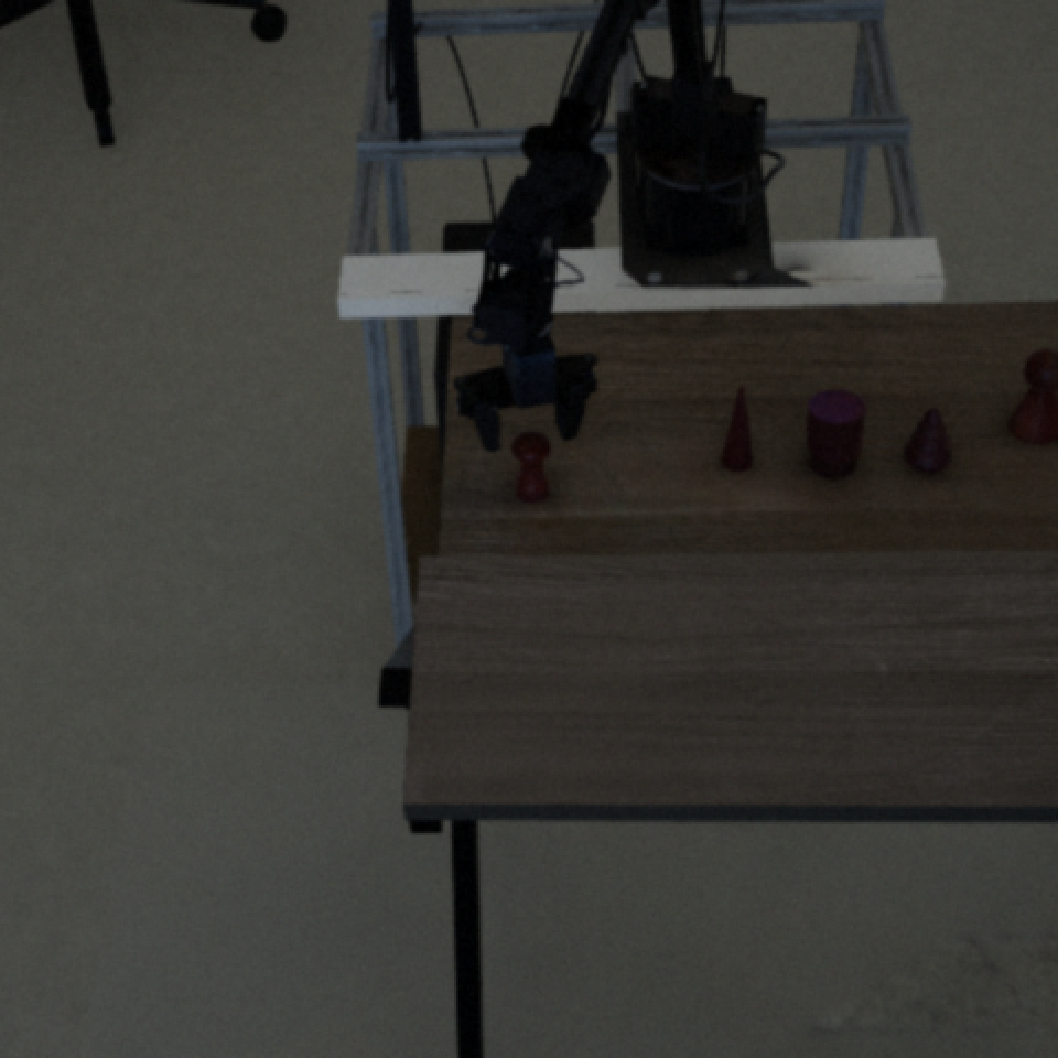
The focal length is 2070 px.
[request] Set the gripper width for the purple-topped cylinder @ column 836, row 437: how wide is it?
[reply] Around 0.04 m.
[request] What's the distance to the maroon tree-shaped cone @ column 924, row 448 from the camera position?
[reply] Around 1.51 m.
